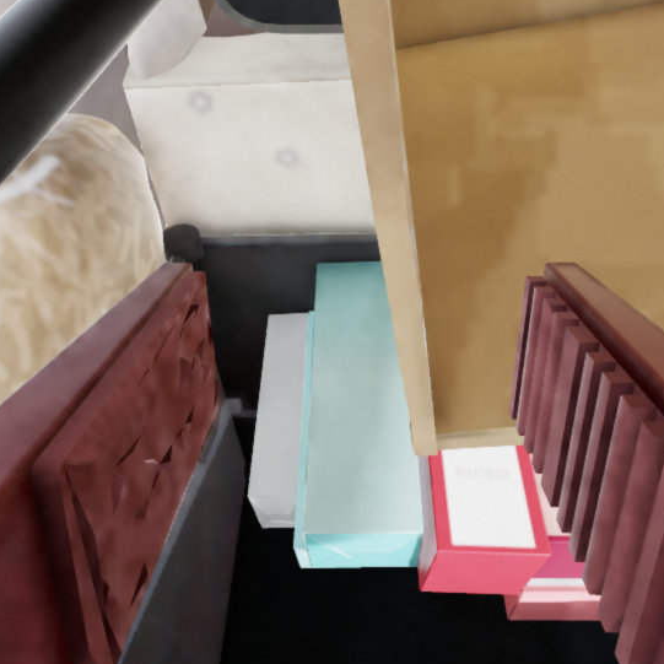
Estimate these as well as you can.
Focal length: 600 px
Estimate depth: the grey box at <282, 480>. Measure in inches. 14.4
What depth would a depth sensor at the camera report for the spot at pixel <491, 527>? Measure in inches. 11.3
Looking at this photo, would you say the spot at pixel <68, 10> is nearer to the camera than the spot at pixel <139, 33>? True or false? True
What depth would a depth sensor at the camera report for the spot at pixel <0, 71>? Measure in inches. 7.3
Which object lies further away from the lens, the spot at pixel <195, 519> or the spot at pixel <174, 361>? spot at pixel <195, 519>
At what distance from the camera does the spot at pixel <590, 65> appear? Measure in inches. 10.6
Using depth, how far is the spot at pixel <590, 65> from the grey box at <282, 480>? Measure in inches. 10.7
